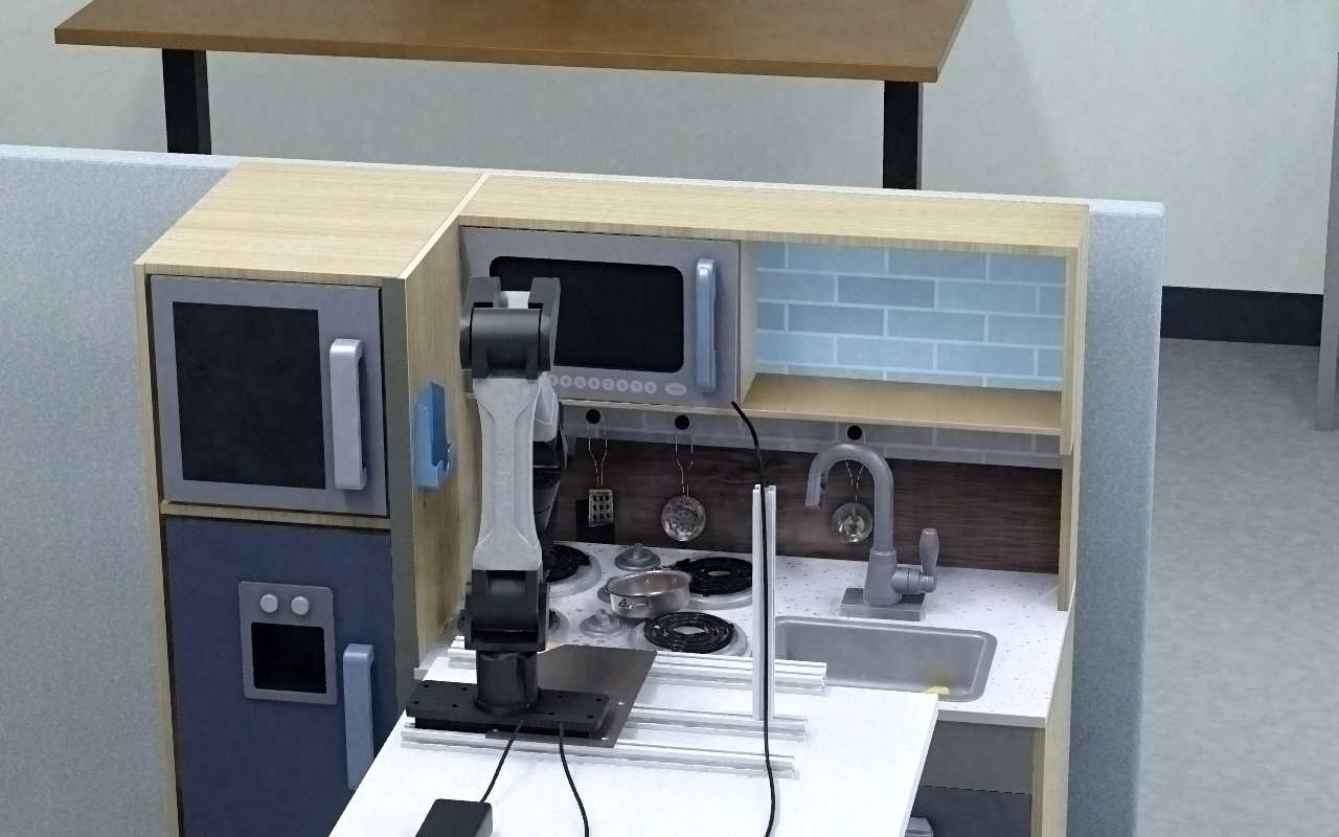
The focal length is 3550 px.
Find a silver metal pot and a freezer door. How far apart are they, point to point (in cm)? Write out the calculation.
Silver metal pot: pixel (657, 593), depth: about 396.6 cm
Freezer door: pixel (243, 356), depth: about 379.9 cm
Offset in the image plane: about 51.4 cm
Depth offset = 396.6 - 379.9 = 16.7 cm
Distance = sqrt(offset in the image plane^2 + depth offset^2) = sqrt(51.4^2 + 16.7^2) = 54.0 cm
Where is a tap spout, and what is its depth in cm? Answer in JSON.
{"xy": [823, 458], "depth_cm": 398.0}
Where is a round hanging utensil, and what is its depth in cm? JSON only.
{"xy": [690, 503], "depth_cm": 416.6}
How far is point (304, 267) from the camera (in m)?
3.77
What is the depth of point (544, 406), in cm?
368.8
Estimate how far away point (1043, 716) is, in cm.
377.0
